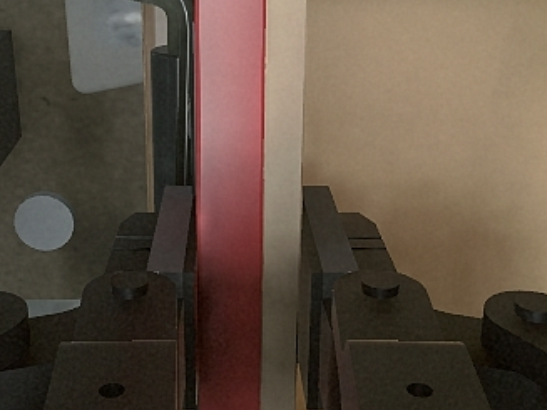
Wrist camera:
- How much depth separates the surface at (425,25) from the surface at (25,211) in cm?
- 61.7 cm
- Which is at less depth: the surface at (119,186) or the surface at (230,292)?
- The surface at (230,292)
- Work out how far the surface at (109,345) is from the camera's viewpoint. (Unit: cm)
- 9.2 cm
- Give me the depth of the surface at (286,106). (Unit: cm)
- 12.0 cm
